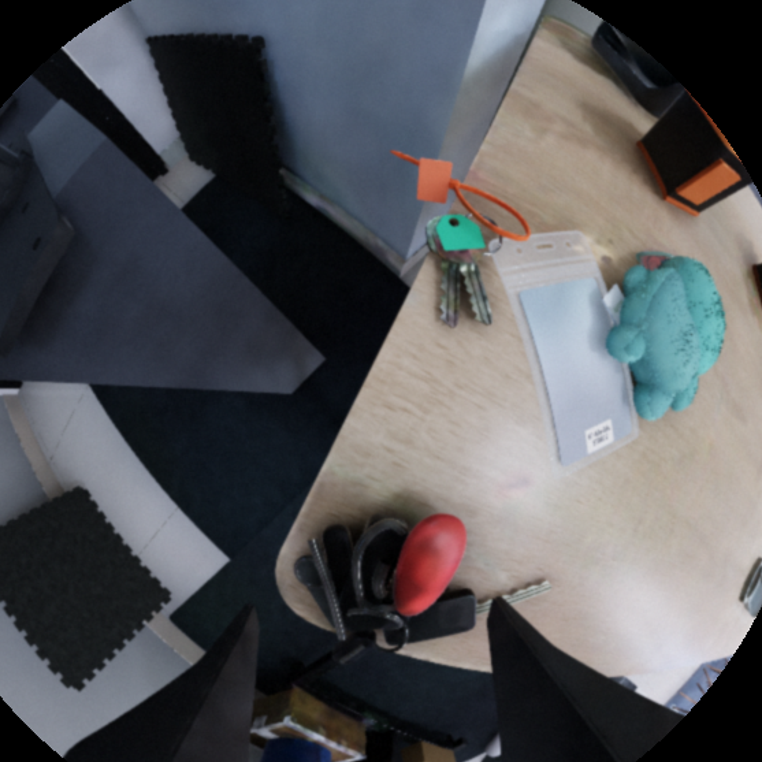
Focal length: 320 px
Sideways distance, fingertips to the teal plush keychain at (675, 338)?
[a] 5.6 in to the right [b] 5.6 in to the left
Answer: a
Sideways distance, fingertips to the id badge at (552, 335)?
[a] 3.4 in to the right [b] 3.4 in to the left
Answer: a
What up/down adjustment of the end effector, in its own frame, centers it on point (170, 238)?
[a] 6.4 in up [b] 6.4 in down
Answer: a
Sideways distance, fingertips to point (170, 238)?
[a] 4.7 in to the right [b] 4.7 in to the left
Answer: b
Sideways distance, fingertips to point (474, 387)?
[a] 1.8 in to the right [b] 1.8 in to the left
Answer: a
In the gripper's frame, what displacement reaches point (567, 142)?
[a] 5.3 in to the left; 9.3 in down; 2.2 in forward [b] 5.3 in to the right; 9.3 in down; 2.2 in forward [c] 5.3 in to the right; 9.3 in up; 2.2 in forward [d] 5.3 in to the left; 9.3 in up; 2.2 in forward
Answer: c
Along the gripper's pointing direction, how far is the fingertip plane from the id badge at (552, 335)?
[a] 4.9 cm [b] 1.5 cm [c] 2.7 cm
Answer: a
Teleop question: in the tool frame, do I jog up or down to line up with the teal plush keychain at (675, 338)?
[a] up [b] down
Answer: a
